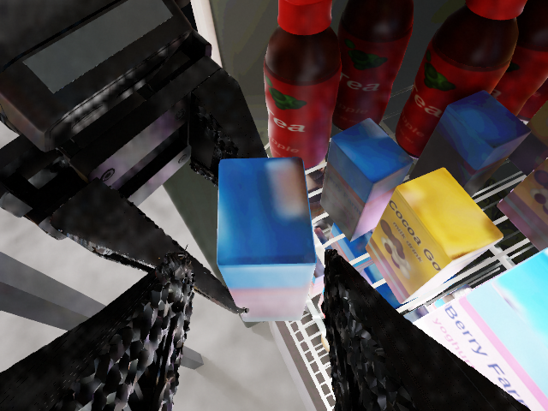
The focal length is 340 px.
[request] Camera distance of the yellow carton seen at (444,216), in cm? No need to be exact. Spell it out.
[reply] Seventeen centimetres
[request] How far does the camera sit from the spot at (419,211), in cm? No need to be exact. Spell it out.
[reply] Seventeen centimetres
[request] So how far away from us is the red bottle seen at (317,75) in this picture, in cm? No need to be exact. Spell it out.
[reply] Twenty centimetres
[request] Could you estimate how far the spot at (437,1) is from the camera, in cm? No need to be exact. Spell it out.
[reply] Twenty-eight centimetres
[request] If I'm looking through this camera, how far away is the small blue topped carton seen at (258,247), in cm? No need to be exact. Spell it out.
[reply] Ten centimetres
